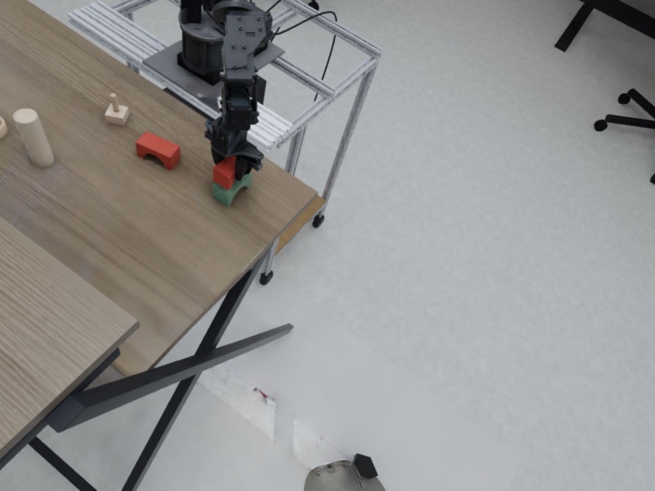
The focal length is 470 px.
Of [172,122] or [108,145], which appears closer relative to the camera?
[108,145]

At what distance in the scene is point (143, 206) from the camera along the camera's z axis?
2.317 ft

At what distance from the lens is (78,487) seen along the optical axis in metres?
0.99

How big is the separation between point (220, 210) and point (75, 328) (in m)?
0.32

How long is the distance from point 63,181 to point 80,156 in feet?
0.18

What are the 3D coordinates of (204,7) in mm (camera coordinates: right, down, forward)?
(-212, -406, 801)

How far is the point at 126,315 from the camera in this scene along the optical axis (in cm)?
47.2

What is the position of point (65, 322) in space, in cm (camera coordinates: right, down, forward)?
(-25.7, 7.5, 45.4)

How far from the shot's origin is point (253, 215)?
0.74m

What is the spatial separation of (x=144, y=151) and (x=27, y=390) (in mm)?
429

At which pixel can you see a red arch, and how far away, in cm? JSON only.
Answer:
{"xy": [153, 143], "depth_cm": 73.7}

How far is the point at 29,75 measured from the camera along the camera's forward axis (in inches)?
31.46

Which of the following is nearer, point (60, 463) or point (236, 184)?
point (236, 184)

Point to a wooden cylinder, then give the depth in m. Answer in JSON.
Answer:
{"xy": [42, 158], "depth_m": 0.689}

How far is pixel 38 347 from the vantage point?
43.6cm

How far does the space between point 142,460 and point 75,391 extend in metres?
0.55

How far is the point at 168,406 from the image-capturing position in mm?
850

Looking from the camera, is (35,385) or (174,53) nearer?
(35,385)

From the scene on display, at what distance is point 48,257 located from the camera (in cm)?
48.7
